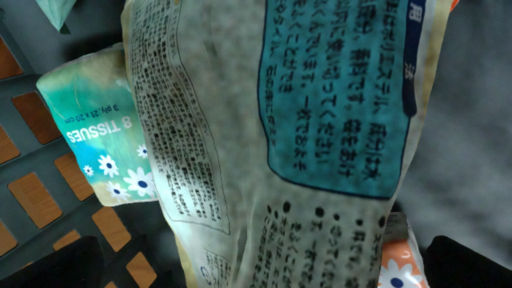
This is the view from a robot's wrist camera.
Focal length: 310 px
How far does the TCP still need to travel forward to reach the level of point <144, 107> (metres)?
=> Approx. 0.033m.
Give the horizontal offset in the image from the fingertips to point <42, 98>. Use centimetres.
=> Approximately 11.6cm to the left.
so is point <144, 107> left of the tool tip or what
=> yes
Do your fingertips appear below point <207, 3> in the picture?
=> Yes.
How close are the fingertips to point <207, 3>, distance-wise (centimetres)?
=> Approximately 7.3cm.
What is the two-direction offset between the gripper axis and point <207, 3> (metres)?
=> The gripper should go 0.015m to the left and 0.069m up.
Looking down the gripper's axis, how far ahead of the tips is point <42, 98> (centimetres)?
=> About 8.7cm along the axis.
